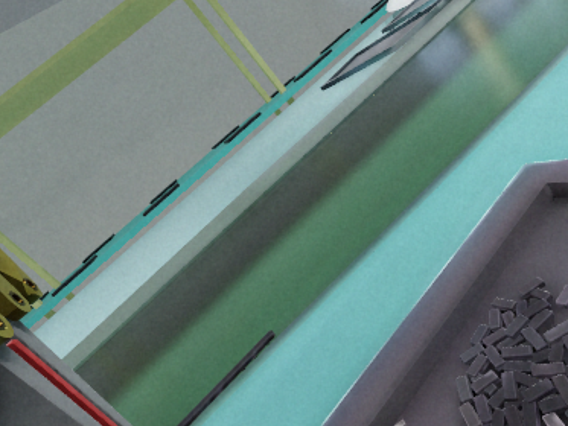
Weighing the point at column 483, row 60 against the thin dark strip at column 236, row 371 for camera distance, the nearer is the thin dark strip at column 236, row 371.
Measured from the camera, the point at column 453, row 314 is six inches away.
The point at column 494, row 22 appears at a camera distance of twenty inches.
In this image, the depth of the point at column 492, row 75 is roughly fourteen inches.
